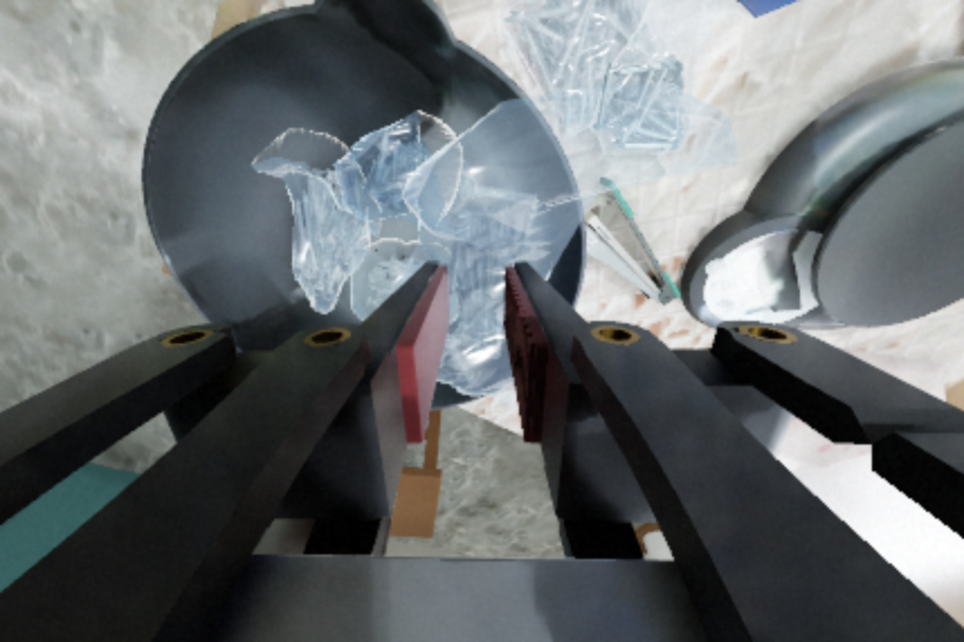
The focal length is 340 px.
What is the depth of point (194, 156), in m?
0.148
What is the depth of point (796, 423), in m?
0.313
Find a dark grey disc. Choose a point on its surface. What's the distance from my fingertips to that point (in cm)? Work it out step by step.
Where the fingertips would meet: at (476, 291), depth ≈ 12.3 cm
Dark grey disc: at (956, 189), depth ≈ 16.9 cm
Ahead = object depth − fingertip depth = 16.9 − 12.3 = 4.6 cm
Right of the fingertips ≈ 23.8 cm
Down from the fingertips ≈ -5.6 cm
Distance = √(ahead² + right² + down²) = √(4.6² + 23.8² + (-5.6)²) = 24.9 cm
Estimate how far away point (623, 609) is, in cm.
2.0
